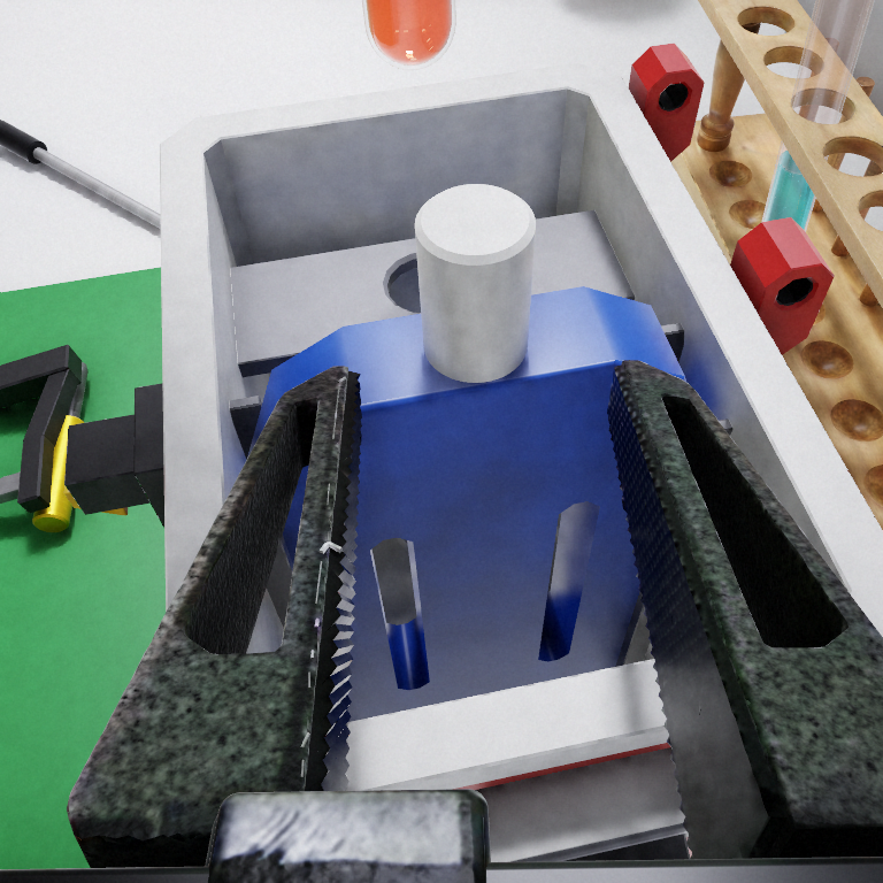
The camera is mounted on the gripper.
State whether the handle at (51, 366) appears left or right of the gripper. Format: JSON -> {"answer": "left"}
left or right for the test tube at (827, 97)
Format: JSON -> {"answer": "right"}
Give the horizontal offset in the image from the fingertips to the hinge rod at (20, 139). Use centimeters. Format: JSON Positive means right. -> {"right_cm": -21.6}
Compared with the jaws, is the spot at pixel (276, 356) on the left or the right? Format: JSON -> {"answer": "left"}
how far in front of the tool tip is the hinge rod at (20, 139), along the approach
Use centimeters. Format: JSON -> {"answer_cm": 33.5}
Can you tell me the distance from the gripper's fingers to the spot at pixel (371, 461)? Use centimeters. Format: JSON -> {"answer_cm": 3.9}
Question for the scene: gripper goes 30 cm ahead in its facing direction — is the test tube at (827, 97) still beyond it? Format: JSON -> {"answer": false}
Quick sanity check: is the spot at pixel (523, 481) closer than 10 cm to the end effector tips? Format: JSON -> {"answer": true}
